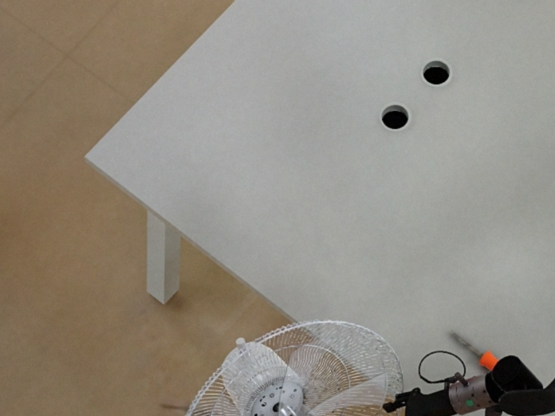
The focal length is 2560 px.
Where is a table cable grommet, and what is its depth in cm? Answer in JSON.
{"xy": [427, 75], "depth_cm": 501.5}
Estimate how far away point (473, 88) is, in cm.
493.2
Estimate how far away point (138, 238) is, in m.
5.636
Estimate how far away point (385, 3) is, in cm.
500.3
